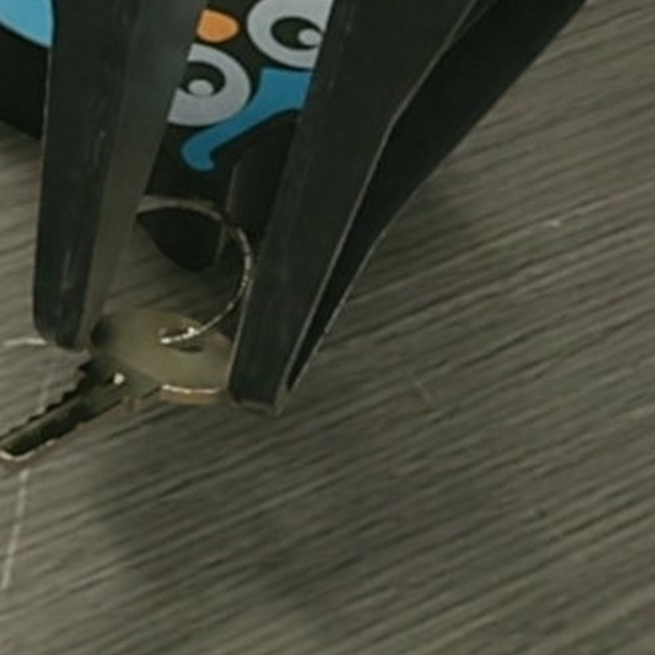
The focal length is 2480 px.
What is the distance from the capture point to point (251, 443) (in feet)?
1.099

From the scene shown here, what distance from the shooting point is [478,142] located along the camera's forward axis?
38.5cm

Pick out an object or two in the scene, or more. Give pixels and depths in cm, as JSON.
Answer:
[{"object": "silver key", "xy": [118, 346], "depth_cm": 29.9}]

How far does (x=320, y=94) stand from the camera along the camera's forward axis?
273 millimetres

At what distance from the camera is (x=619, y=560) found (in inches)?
13.04

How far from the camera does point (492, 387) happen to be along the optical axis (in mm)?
349

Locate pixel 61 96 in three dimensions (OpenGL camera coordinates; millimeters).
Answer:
(-30, 26, -281)

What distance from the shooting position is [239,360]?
0.287 metres

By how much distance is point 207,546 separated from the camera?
322 mm

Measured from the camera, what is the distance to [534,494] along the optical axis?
337mm

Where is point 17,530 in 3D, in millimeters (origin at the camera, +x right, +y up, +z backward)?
(-40, -26, -318)
